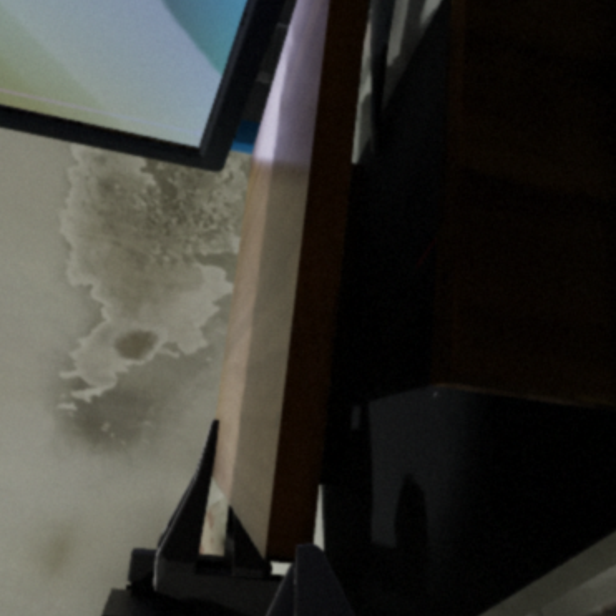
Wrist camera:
Camera distance of the spot at pixel <487, 39> (centimeters)? No need to be exact.
24

What is the distance between the camera and the spot at pixel <530, 120> (centimeters)? No need to be exact.
24

How far do you reckon the spot at pixel <402, 596> is from the spot at pixel <243, 535> (centimeters)? No need to be exact.
8

What's the distance to the spot at pixel <402, 596> from the camera position (centimeters)? No need to be exact.
38

